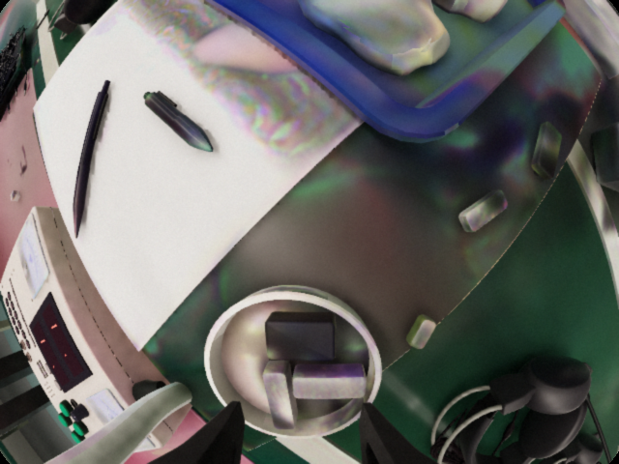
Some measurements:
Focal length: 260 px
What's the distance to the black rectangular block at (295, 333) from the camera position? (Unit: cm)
11.6 centimetres
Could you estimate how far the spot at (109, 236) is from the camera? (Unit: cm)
14.3 centimetres
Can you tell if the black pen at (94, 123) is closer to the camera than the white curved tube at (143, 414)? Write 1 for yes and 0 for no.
0
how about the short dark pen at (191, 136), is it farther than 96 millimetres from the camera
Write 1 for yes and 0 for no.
1
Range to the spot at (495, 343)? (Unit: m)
0.190 metres
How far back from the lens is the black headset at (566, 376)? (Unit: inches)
5.0 inches
